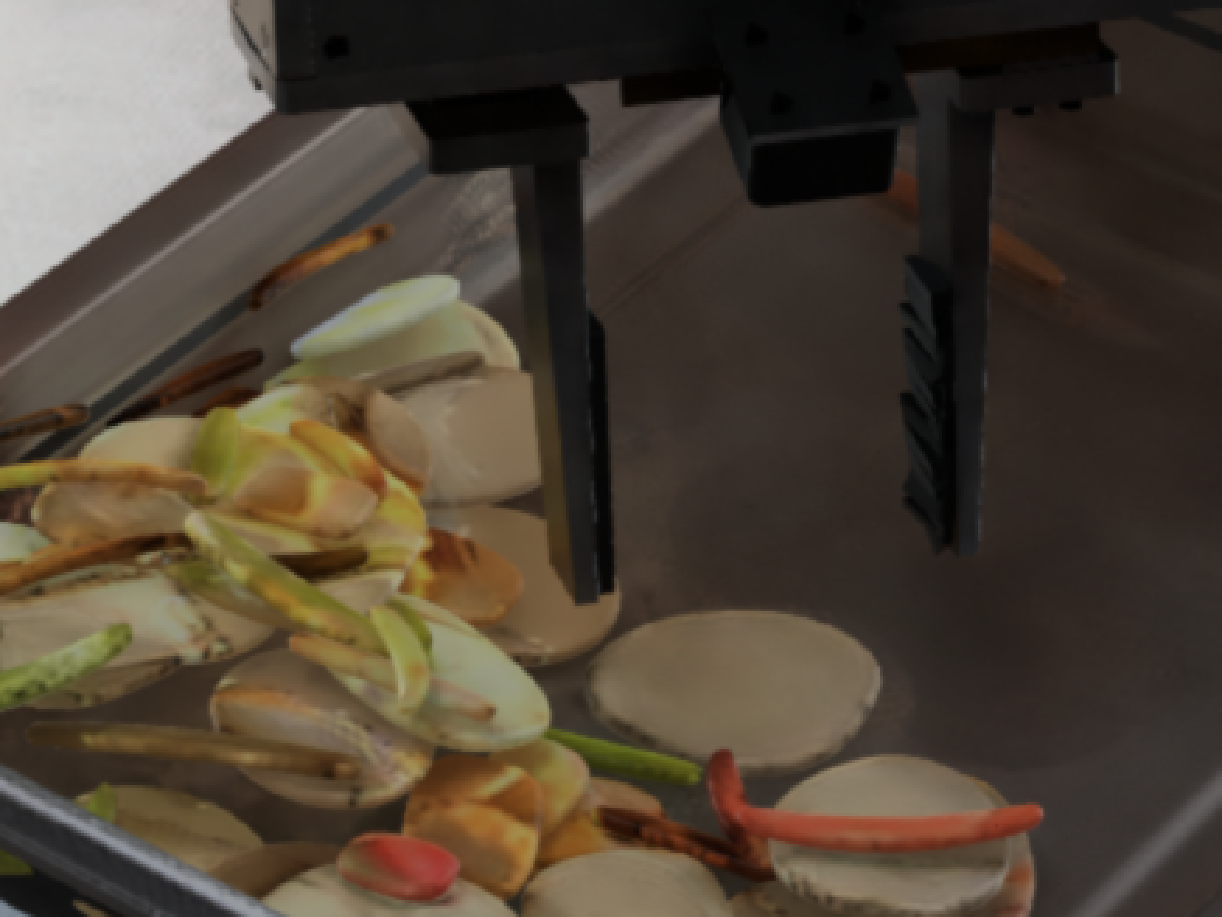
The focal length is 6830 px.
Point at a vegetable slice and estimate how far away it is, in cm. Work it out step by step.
Location: (741, 699)
Edges: (582, 694), (877, 694)
Apparent size = 877 − 582 = 295 px
True size ≈ 5.0 cm
Distance = focal length × true size ÷ apparent size = 6830 × 5.0 ÷ 295 = 115.8 cm
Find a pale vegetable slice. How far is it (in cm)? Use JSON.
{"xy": [357, 708], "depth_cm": 114.1}
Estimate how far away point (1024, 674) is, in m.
1.179
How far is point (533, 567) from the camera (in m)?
1.192
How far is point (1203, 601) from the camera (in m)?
1.194
